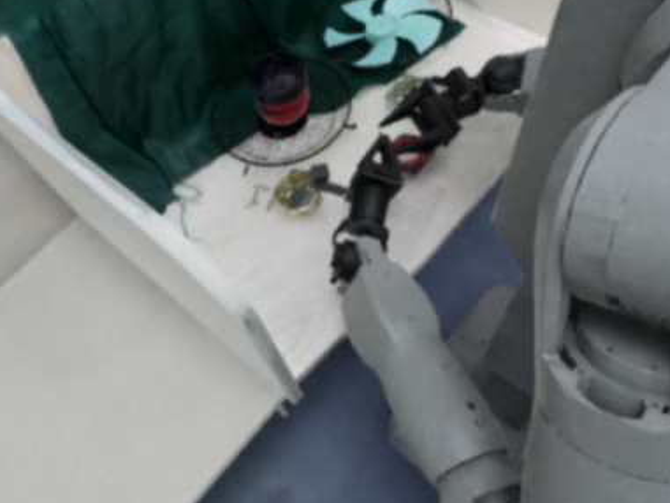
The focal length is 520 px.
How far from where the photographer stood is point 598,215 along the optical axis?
26.7 centimetres

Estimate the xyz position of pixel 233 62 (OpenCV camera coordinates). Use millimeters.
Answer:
(-226, -409, 1110)

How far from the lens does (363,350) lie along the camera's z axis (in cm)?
70.9

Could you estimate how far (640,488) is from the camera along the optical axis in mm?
322

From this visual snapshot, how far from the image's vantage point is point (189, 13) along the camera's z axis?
38.09 inches

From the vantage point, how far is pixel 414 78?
1.101 metres

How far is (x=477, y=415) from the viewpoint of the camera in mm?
596

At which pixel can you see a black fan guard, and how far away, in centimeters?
(278,132), 110.2 centimeters

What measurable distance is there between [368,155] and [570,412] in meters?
0.558

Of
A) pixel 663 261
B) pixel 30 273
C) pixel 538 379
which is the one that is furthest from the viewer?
pixel 30 273

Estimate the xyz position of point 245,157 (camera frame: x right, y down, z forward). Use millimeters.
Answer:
(-193, -197, 1073)

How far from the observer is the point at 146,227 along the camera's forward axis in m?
0.476

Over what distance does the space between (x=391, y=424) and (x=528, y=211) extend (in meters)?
0.841

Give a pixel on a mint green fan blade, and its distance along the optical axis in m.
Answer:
(382, 53), 1.139 m

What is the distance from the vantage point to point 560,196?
0.281 m

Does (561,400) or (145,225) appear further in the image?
(145,225)

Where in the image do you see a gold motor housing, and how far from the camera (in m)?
[299, 178], 1.025 m

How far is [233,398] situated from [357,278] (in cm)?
30.7

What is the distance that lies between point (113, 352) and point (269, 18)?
2.488ft

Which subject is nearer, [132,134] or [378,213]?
[378,213]

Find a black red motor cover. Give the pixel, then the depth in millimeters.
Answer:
(289,94), 994 millimeters
